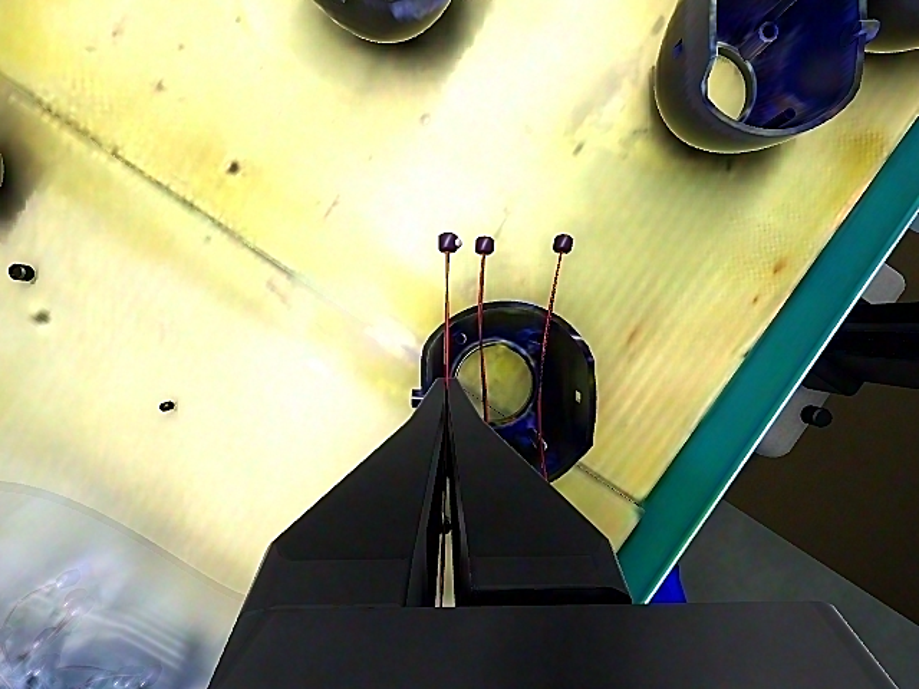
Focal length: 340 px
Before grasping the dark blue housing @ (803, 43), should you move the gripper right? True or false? True.
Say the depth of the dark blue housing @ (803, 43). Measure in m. 0.128 m.
